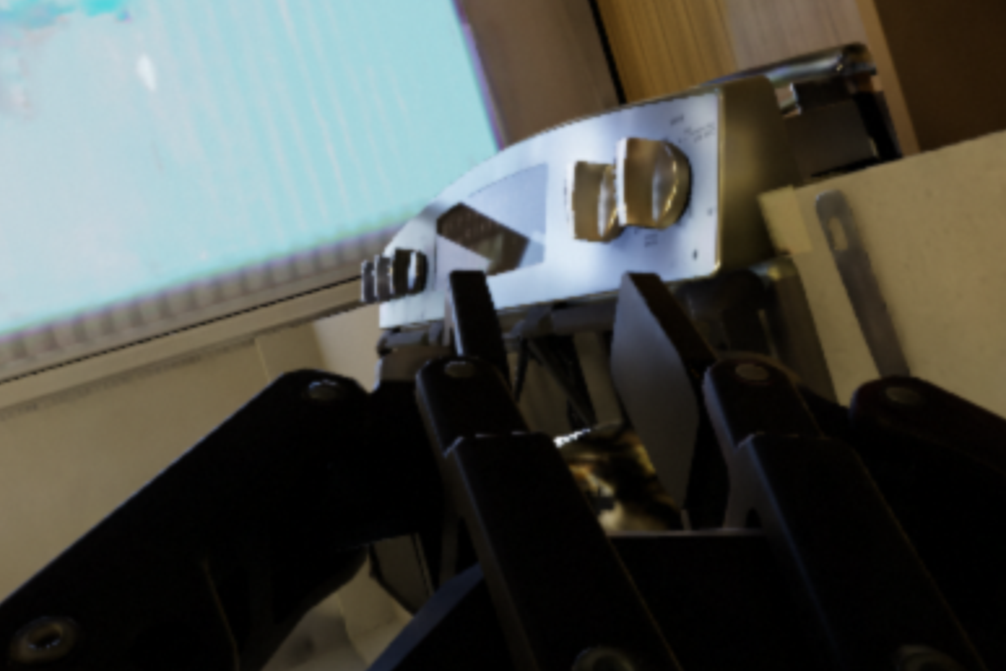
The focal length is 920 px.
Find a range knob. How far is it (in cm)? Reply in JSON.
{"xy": [638, 178], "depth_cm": 54.4}
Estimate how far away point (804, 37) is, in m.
1.640
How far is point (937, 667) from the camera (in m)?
0.072
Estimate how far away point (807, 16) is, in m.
1.621
